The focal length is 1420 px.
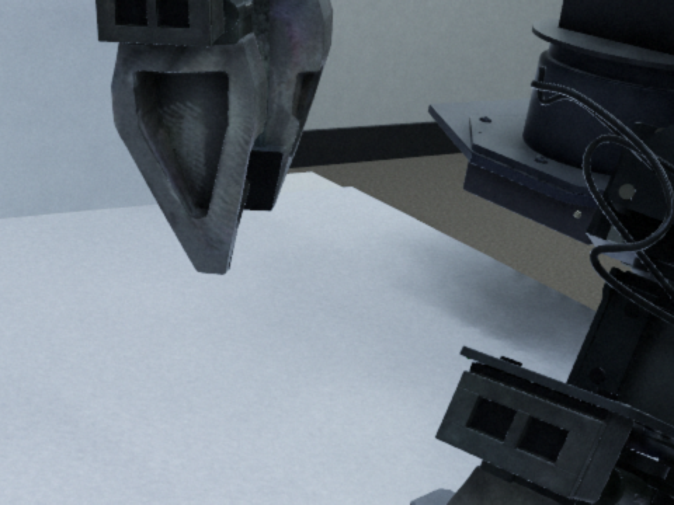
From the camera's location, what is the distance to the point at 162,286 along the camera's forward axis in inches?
32.33

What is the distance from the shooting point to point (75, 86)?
0.883m

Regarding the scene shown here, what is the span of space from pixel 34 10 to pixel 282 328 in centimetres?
24.7

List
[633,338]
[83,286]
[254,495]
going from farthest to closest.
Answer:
[83,286], [254,495], [633,338]

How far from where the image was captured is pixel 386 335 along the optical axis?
0.807 meters

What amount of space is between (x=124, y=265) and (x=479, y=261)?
25.0 cm

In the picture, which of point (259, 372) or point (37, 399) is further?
point (259, 372)

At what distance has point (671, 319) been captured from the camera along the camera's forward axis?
14.36 inches

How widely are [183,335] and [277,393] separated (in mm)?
76

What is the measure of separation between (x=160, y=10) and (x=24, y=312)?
0.370 metres

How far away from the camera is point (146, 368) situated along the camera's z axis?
715 mm

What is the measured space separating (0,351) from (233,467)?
0.490 ft

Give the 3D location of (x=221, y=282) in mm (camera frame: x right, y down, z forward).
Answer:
(-69, 18, 843)

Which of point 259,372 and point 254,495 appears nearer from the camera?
point 254,495

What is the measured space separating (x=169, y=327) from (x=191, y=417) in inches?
4.14

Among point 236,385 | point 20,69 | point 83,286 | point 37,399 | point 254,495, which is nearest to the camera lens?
point 254,495

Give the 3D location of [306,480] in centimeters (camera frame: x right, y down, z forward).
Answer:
(-1.3, 10.2, 63.3)

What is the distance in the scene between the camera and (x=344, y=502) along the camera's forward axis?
61.9cm

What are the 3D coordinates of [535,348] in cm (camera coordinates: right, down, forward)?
(11.5, 5.6, 82.6)

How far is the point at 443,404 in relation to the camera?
73.2 cm

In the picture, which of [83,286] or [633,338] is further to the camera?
[83,286]

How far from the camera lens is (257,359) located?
74.7 cm

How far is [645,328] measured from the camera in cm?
38.3
